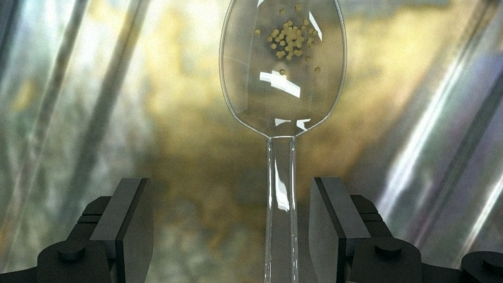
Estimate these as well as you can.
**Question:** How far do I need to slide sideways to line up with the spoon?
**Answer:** It's 1.9 centimetres to the right.

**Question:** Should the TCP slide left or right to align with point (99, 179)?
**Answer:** left

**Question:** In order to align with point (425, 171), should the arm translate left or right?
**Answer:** I'd say right.

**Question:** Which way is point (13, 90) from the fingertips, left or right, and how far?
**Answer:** About 5.8 centimetres to the left.

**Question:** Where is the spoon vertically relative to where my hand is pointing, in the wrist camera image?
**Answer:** Move 2.9 centimetres up.

